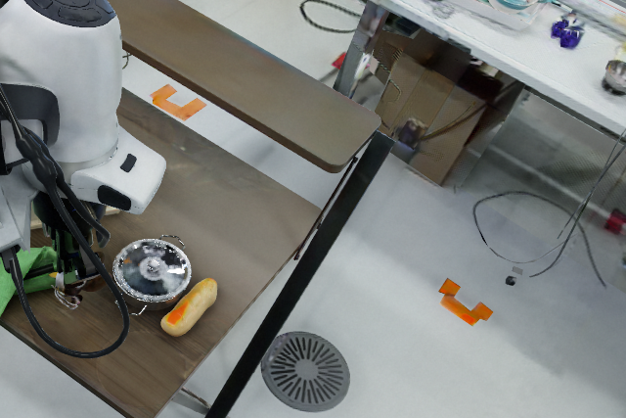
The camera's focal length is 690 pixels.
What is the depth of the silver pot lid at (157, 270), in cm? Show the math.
Physical span: about 9.8 cm
Edges: (114, 270), (191, 270)
Span in pixels = 191 - 114 = 77 px
Depth = focal length * physical span / span in pixels = 690 * 9.8 / 77 = 87.8 cm
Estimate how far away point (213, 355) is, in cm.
168.8
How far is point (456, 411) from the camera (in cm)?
172.8
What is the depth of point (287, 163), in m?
2.126
